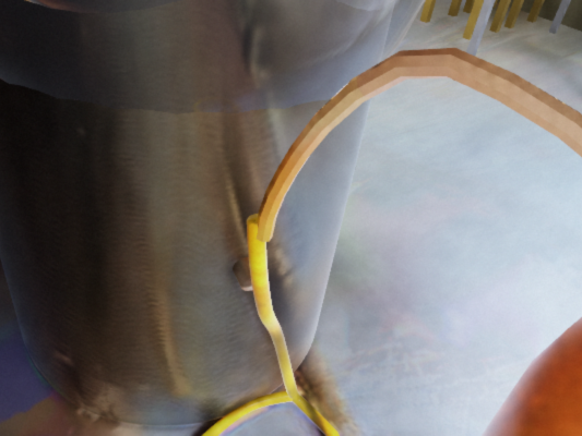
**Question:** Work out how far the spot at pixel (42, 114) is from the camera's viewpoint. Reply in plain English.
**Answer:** From the look of it, the spot at pixel (42, 114) is 46.6 centimetres from the camera.

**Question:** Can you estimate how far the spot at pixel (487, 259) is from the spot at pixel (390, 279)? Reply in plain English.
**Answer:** The distance separating the spot at pixel (390, 279) and the spot at pixel (487, 259) is roughly 25.3 centimetres.

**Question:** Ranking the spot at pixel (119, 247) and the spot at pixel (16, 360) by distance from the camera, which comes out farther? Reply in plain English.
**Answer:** As for the spot at pixel (119, 247) and the spot at pixel (16, 360), the farther away is the spot at pixel (16, 360).

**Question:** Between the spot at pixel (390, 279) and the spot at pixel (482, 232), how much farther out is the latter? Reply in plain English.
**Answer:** Depth-wise, the spot at pixel (482, 232) exceeds the spot at pixel (390, 279) by 17.1 centimetres.

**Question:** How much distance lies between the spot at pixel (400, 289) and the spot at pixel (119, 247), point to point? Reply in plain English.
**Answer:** distance from the spot at pixel (400, 289) to the spot at pixel (119, 247) is roughly 66.2 centimetres

